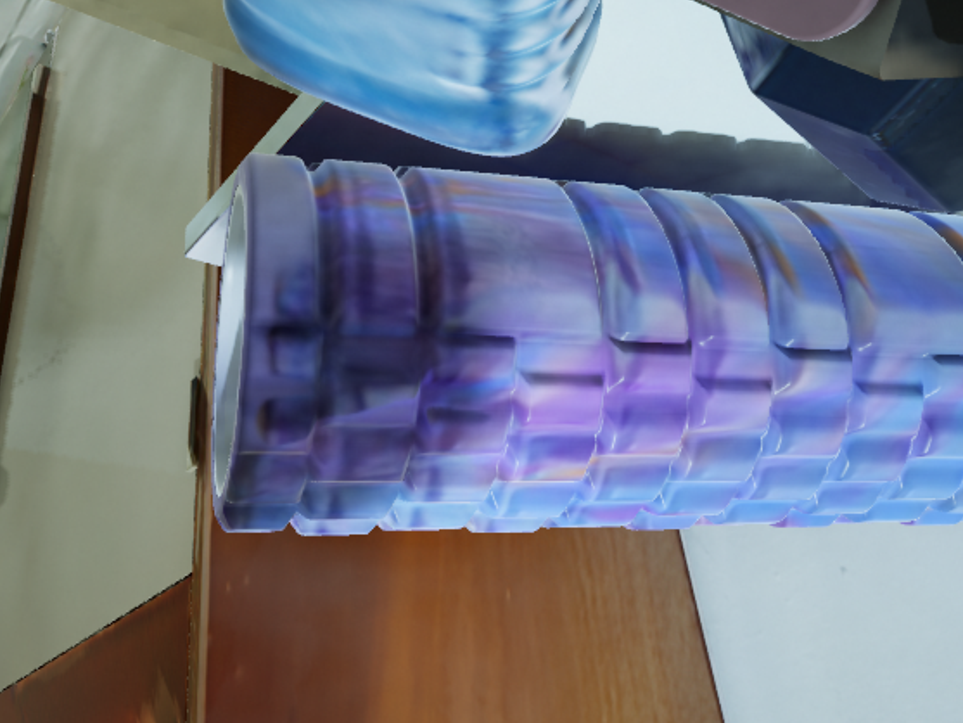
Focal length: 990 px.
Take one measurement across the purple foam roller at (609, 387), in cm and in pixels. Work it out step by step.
Physical size ≈ 12.4 cm
Endpoints: (603, 525), (618, 185)
Size in the image = sqrt((618 - 603)^2 + (525 - 185)^2) = 340 px
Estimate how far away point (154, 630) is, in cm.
57.6
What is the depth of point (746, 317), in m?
0.341
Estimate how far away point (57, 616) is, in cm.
70.9
